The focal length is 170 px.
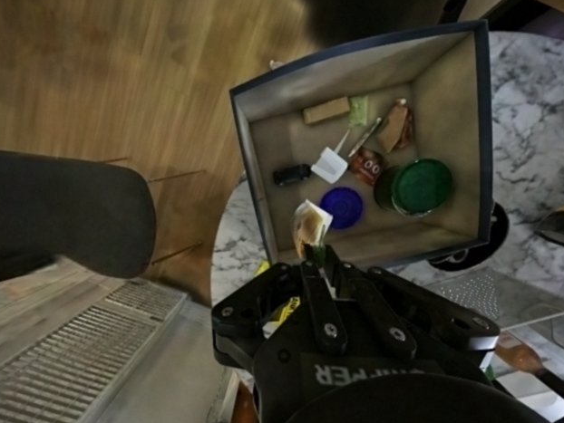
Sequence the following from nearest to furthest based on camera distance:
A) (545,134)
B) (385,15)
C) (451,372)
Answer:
1. (451,372)
2. (545,134)
3. (385,15)

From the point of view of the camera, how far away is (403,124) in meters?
0.307

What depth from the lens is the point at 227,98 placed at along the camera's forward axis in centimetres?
96.8

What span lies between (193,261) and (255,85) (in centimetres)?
122.5

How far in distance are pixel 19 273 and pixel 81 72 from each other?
106.2 centimetres

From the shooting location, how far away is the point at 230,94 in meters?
0.211

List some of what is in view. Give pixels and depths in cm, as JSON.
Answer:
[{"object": "light green packet", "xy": [356, 107], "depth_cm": 31.0}, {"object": "chair", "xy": [99, 208], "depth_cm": 62.9}, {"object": "small packet", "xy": [318, 223], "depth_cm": 17.6}]

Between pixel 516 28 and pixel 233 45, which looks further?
pixel 233 45

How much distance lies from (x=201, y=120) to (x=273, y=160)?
902 mm

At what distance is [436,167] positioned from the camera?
0.866 ft

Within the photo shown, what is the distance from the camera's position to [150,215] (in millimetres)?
655

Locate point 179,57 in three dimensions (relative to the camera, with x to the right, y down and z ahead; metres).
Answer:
(-0.552, -0.829, 0.931)

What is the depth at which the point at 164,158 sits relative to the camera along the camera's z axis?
1040 millimetres

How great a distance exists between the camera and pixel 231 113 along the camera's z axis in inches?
38.74

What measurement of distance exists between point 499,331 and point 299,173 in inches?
11.10

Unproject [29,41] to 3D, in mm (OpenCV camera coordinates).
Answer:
(-1346, -911, 927)

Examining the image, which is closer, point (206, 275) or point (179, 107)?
point (179, 107)

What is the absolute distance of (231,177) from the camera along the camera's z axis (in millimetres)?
1058
